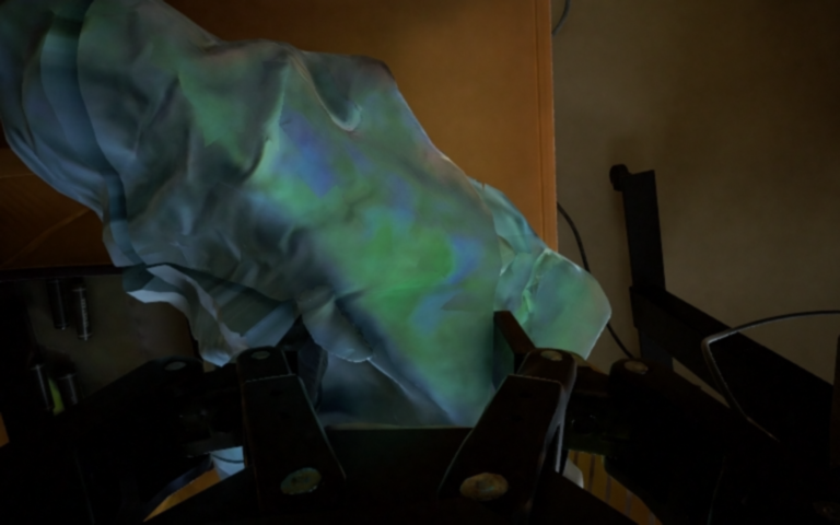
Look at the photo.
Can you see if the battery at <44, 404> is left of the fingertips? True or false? True
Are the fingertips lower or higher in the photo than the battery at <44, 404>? Higher
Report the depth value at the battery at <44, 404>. About 41.8 centimeters
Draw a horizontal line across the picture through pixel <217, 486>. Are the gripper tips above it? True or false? True
